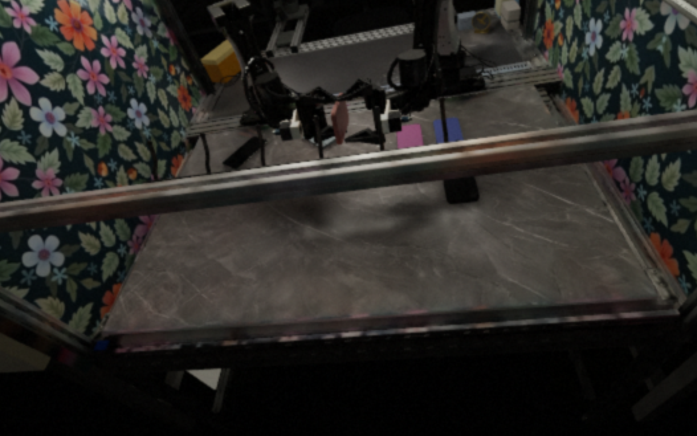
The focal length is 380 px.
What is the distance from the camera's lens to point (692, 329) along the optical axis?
666mm

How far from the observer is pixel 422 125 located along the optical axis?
110.0 cm

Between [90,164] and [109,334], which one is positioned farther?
[90,164]

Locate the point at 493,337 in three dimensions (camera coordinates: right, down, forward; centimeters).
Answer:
(28.3, 23.1, 73.8)

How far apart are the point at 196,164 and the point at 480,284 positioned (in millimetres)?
922

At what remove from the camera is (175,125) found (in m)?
1.305

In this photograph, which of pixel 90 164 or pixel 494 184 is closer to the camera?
pixel 494 184

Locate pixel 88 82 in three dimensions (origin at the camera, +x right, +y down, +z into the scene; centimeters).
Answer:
(-66.0, -34.5, 96.2)

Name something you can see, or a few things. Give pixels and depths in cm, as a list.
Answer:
- pink phone case (339, 114): 81.7 cm
- box (513, 21): 132.6 cm

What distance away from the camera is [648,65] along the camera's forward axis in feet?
2.345

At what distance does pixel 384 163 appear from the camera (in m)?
0.416

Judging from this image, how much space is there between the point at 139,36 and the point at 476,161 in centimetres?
119.9

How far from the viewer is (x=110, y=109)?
3.381 feet

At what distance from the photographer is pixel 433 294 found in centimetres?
74.5

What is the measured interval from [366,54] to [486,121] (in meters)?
0.646

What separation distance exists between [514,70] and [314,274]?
3.006 ft

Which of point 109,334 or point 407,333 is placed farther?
point 109,334

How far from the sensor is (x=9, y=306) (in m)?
0.711
